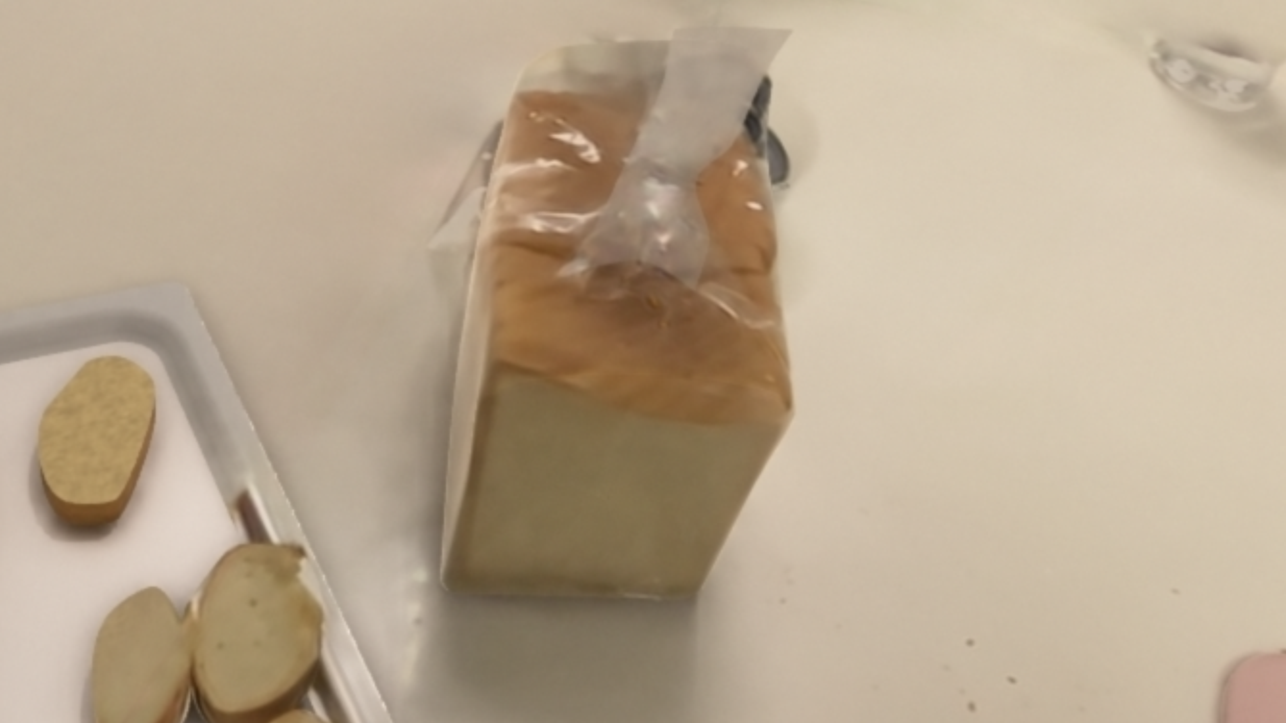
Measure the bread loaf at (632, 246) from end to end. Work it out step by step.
Real size ~ 26.0 cm
Endpoints: (611, 597), (645, 40)
Apparent size = sqrt((645 - 611)**2 + (597 - 40)**2) = 558 px
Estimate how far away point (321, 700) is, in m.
0.552
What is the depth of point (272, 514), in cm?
59.7
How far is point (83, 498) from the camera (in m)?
0.581
